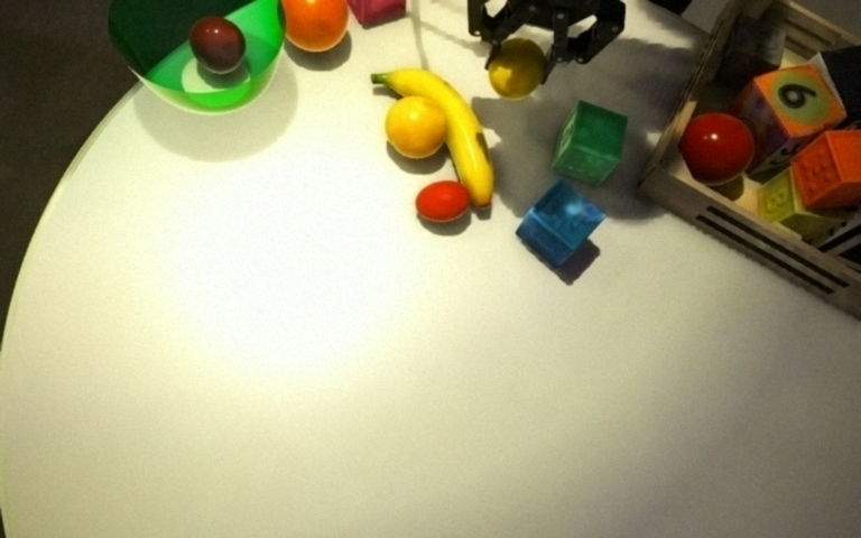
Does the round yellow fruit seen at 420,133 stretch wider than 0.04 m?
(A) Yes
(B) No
(A) Yes
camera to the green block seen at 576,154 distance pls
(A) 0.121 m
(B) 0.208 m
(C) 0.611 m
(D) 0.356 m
(C) 0.611 m
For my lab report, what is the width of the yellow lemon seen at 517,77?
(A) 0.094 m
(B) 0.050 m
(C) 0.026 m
(B) 0.050 m
